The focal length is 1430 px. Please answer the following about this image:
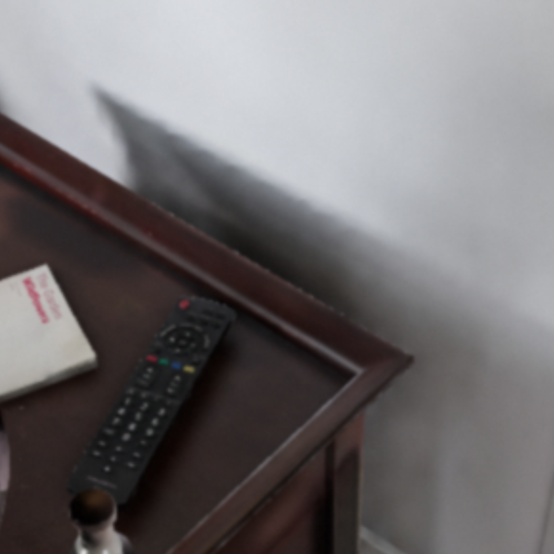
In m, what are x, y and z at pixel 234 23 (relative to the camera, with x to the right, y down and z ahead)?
(-0.037, -0.212, 1.214)

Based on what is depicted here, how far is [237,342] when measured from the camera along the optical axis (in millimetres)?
1166

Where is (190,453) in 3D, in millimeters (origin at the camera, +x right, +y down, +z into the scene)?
(-66, 135, 1088)

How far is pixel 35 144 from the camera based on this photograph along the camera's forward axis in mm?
1309

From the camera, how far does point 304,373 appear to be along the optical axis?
1.14m

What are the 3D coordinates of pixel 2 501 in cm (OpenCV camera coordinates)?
(-8.5, 7.0, 43.7)

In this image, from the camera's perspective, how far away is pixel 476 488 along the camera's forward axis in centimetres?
139.0

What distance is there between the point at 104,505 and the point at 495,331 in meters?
0.79

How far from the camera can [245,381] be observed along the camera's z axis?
1138 millimetres

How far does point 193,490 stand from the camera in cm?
106.4

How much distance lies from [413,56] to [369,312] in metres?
0.31

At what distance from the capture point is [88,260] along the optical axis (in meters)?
1.24

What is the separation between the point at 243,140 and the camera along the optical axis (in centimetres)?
130.3

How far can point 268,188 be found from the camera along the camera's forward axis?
1.32 metres
